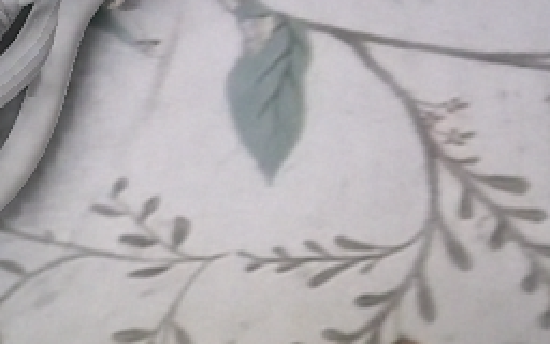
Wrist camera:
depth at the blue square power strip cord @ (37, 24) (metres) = 0.256
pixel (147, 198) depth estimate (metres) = 0.248
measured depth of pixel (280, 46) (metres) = 0.262
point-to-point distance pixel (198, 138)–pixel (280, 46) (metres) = 0.024
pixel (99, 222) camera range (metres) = 0.247
